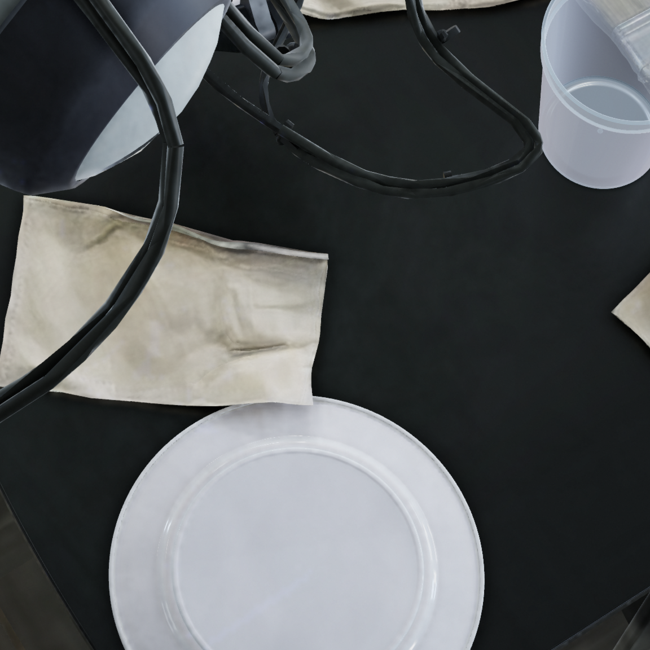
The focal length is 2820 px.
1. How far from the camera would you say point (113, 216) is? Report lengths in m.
1.5
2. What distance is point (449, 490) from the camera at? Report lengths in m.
1.4
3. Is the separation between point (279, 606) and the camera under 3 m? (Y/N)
Y
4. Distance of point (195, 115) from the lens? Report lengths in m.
1.5
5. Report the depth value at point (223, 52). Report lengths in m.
1.5
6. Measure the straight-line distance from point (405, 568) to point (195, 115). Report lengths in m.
0.3
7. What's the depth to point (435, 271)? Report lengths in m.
1.5
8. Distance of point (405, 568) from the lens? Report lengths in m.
1.4
